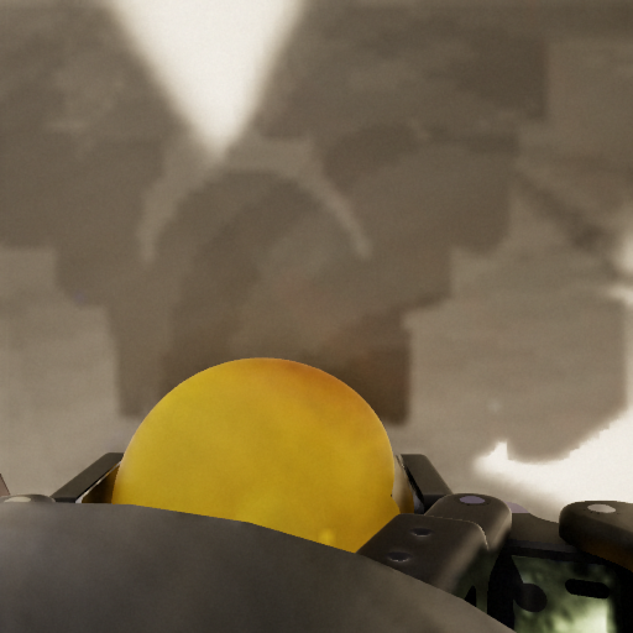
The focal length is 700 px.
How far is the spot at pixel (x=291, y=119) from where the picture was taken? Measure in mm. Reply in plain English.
From the lens, the spot at pixel (x=291, y=119) is about 175 mm away.

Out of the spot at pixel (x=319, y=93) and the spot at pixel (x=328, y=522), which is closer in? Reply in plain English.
Of the spot at pixel (x=319, y=93) and the spot at pixel (x=328, y=522), the shallower in depth is the spot at pixel (x=328, y=522).

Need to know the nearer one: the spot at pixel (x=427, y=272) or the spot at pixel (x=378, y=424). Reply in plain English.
From the camera's viewpoint, the closer of the spot at pixel (x=427, y=272) and the spot at pixel (x=378, y=424) is the spot at pixel (x=378, y=424).

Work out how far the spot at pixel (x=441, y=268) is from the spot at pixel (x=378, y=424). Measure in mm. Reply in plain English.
The spot at pixel (x=441, y=268) and the spot at pixel (x=378, y=424) sit about 53 mm from each other.

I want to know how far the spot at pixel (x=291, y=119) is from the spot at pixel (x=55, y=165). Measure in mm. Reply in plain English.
The distance of the spot at pixel (x=291, y=119) from the spot at pixel (x=55, y=165) is about 60 mm.

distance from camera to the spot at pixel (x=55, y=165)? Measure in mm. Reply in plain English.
The camera sees the spot at pixel (x=55, y=165) at a depth of 176 mm.

